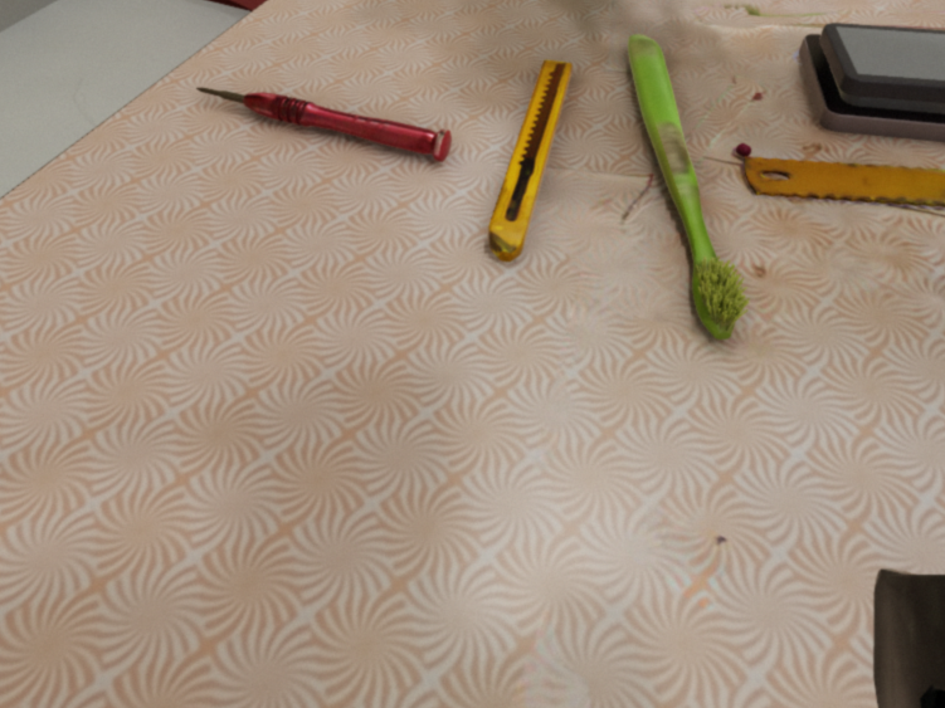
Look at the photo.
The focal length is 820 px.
With respect to the fingers, the red screwdriver at column 441, row 145 is located on the right.
For the jaws to reach the green toothbrush at column 719, row 286, they need to travel 10 centimetres to the right, 3 centimetres up and 19 centimetres forward.
The gripper, to aim squarely at the yellow box cutter at column 522, row 205, must move in the image up.
Along the gripper's pointing direction, pixel column 434, row 141 lies ahead of the fingertips by 25 centimetres.
Lining the jaws up with pixel column 434, row 141 requires a translation of 1 centimetre to the right and 9 centimetres up.
